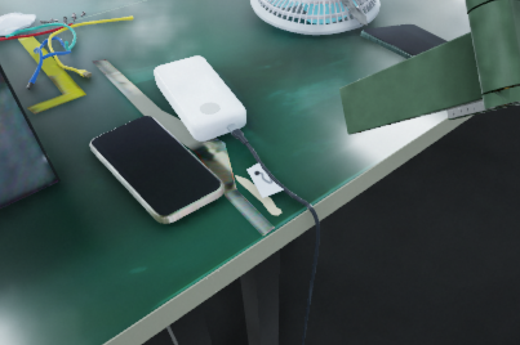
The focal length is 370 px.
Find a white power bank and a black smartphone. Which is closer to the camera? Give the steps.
White power bank: at (201, 111), depth ≈ 41.3 cm
Black smartphone: at (182, 192), depth ≈ 34.6 cm
Comparison: 34.6 < 41.3
Answer: black smartphone
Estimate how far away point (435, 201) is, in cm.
132.3
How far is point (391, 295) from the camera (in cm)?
107.8
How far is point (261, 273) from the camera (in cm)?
48.5
